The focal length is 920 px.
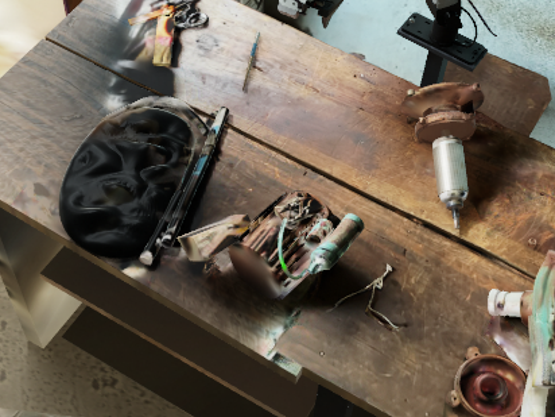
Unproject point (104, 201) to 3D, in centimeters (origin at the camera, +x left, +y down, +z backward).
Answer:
(35.7, -1.4, -190.5)

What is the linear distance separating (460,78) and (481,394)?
1.176 m

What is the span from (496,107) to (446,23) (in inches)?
21.07

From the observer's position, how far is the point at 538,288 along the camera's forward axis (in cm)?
165.8

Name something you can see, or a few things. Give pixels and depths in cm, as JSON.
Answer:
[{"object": "scissors", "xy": [174, 11], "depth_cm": 225.4}, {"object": "reddish-brown motor end cover", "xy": [486, 396], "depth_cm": 169.1}, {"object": "rusty pump", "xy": [447, 122], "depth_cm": 192.7}]

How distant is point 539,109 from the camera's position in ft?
8.410

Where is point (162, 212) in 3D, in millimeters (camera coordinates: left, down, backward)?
(238, 8, -1903)

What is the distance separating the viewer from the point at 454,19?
2.098 m

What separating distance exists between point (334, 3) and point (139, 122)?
494mm

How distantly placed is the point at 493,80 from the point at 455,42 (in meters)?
0.470

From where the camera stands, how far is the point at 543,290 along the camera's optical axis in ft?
5.417

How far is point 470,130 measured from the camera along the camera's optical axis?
1.986 meters

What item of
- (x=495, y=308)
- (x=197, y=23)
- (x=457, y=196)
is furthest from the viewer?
(x=197, y=23)

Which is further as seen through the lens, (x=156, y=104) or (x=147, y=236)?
(x=156, y=104)

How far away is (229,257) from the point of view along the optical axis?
71.22 inches

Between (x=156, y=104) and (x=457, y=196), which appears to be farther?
(x=156, y=104)

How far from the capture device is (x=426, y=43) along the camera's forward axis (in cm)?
221.0

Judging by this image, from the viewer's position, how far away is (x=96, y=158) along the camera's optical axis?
1.959 meters
